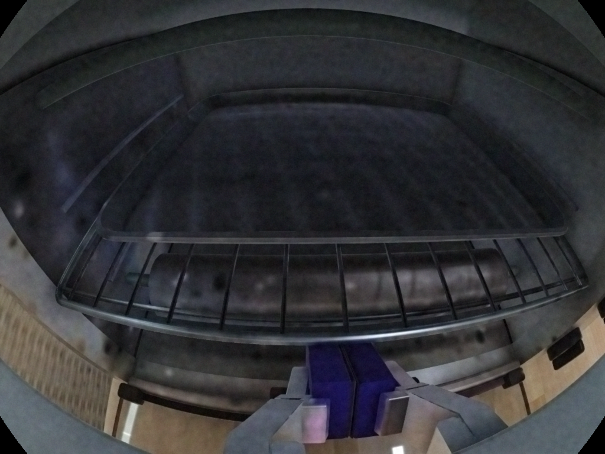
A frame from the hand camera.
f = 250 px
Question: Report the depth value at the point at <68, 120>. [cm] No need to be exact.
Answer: Looks like 8 centimeters.

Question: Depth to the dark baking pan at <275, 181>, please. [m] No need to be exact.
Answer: Estimated at 0.12 meters.

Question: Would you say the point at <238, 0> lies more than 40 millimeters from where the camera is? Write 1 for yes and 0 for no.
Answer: 1

